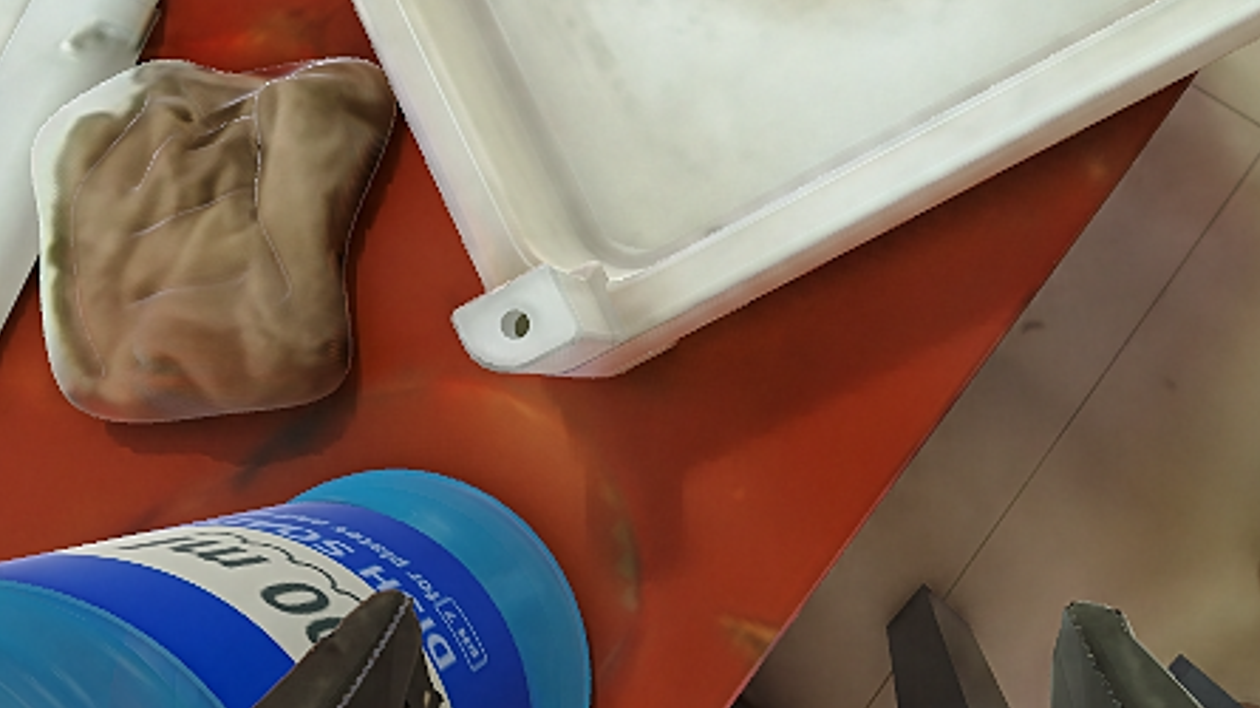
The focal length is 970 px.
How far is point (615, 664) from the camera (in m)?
0.286
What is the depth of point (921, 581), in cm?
75.6
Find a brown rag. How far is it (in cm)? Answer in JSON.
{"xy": [193, 290], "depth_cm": 28.4}
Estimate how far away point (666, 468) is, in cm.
29.1
